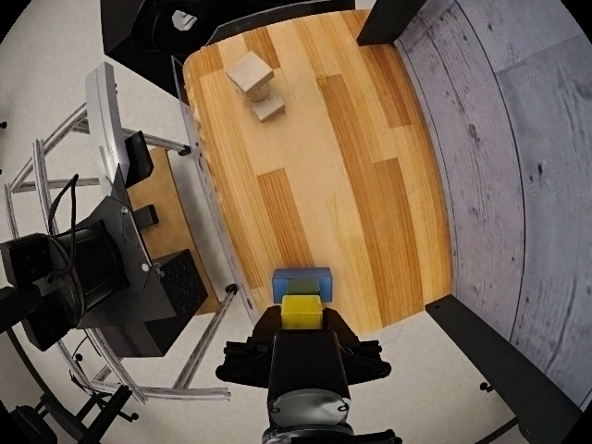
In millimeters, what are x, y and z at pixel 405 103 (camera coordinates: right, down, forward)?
(124, -134, 225)

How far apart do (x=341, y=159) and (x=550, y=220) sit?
20.2cm

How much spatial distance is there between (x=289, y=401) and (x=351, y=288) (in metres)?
0.21

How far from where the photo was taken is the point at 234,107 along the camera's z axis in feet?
0.75

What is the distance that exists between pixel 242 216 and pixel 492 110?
0.26 m

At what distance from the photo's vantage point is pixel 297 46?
21.6cm

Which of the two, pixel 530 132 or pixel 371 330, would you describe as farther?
pixel 371 330

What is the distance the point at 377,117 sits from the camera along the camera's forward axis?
229mm

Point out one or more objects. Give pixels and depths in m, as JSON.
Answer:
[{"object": "natural wooden plank", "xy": [270, 108], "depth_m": 0.215}, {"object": "natural wooden block", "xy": [246, 77], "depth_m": 0.168}]

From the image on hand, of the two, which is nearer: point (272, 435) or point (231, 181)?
point (272, 435)

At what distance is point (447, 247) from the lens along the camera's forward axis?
0.25 metres

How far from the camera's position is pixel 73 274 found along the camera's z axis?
14.5 cm

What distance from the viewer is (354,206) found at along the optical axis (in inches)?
9.69

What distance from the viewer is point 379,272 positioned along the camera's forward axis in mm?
259

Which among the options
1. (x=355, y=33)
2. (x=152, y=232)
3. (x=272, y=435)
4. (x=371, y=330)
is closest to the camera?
(x=272, y=435)

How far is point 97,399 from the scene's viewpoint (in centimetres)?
90.3

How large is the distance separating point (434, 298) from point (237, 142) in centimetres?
30.6

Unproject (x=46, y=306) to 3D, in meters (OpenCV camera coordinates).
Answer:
(-0.238, 0.081, 0.126)
